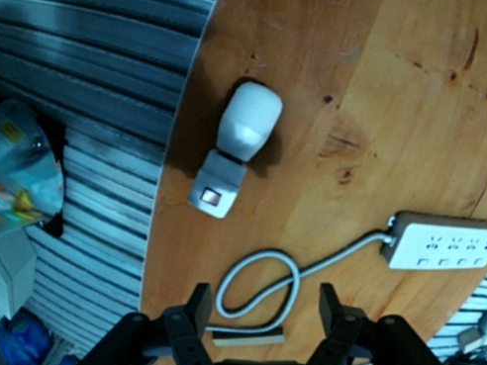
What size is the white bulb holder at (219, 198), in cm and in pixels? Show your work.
True size ~ 5.2 cm
Opposite edges: (203, 210), (229, 160)
Size in pixels = sqrt((229 - 203)**2 + (210 - 160)**2) = 56 px
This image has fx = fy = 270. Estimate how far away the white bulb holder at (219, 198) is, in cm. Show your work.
Depth = focal length * true size / size in pixels = 270 * 5.2 / 56 = 25.1 cm
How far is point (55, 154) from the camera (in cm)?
27.9
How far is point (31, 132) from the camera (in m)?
0.253
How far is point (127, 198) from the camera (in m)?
0.316
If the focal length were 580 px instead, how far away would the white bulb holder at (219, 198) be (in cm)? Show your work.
Depth = focal length * true size / size in pixels = 580 * 5.2 / 56 = 53.9 cm
